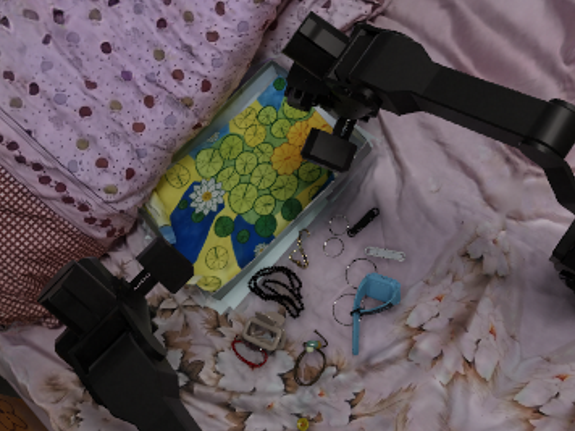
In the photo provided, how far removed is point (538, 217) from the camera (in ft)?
3.613

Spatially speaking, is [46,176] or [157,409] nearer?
[157,409]

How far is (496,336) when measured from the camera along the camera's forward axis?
3.491ft

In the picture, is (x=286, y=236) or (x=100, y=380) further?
(x=286, y=236)

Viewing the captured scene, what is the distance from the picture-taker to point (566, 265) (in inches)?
35.74

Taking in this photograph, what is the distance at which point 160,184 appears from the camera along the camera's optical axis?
1329 mm

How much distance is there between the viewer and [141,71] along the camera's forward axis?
117.9 centimetres

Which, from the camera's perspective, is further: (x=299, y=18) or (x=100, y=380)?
(x=299, y=18)

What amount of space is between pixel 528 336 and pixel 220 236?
504mm

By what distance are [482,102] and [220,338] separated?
2.160 feet

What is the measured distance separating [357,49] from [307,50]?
5.5 cm

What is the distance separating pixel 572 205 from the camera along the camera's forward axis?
2.232ft

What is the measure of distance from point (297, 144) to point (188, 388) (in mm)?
442

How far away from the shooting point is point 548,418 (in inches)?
39.87

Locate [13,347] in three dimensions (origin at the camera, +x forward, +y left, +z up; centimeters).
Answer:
(130.8, 49.0, -23.7)

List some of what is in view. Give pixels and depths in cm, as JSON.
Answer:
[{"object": "blue smart watch", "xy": [386, 288], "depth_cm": 112.1}]

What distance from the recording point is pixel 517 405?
1.027m

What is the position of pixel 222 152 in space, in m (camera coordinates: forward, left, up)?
(1.331, 0.118, 0.113)
